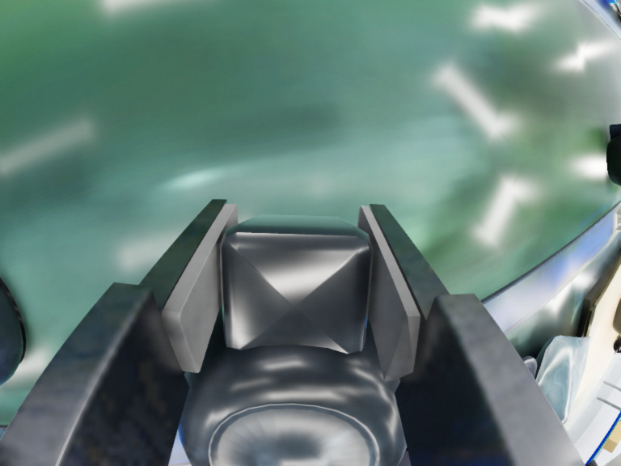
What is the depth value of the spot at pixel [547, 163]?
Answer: The spot at pixel [547, 163] sits about 21.4 cm away.
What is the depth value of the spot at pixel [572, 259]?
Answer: The spot at pixel [572, 259] sits about 24.2 cm away.
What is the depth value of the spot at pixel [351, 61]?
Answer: The spot at pixel [351, 61] sits about 14.7 cm away.
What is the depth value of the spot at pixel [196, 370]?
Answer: The spot at pixel [196, 370] sits about 4.3 cm away.
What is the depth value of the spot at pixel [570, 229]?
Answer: The spot at pixel [570, 229] sits about 24.2 cm away.
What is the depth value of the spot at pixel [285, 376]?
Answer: The spot at pixel [285, 376] sits about 5.3 cm away.
